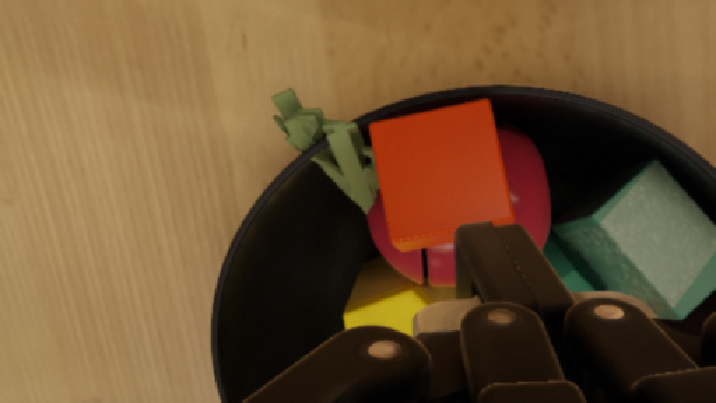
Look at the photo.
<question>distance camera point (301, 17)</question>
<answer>approx. 28.2 centimeters</answer>
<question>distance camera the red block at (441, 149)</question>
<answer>approx. 21.5 centimeters</answer>
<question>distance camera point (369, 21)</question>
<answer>approx. 28.1 centimeters</answer>
